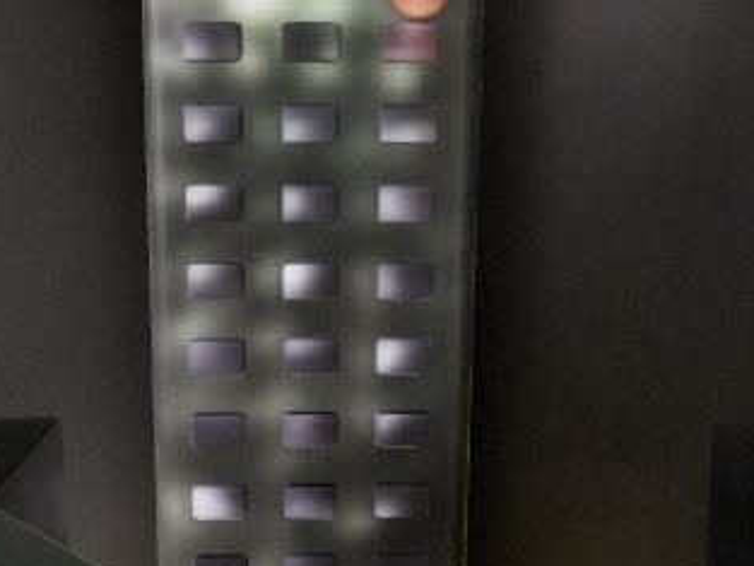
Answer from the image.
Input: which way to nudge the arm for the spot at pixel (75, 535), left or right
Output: left
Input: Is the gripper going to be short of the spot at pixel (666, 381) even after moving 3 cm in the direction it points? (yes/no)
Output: yes
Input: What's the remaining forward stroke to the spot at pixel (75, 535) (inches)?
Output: 2.2
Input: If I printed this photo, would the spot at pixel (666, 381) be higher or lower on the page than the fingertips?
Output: higher
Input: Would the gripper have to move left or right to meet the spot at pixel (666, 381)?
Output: right
